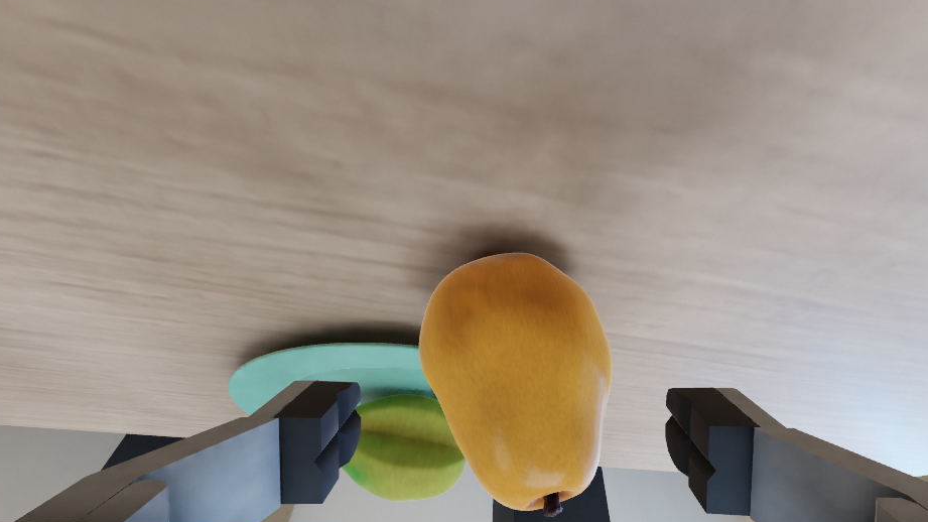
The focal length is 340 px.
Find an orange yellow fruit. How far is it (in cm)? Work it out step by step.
Pixel: (515, 323)
Endpoints: (446, 420), (608, 343)
Apparent span = sqrt((608 - 446)**2 + (420 - 343)**2) = 179 px
Actual span ~ 5.7 cm
Depth = focal length * actual span / apparent span = 340 * 5.7 / 179 = 10.8 cm
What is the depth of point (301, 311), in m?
0.177
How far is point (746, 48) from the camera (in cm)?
8.5
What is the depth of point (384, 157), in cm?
10.9
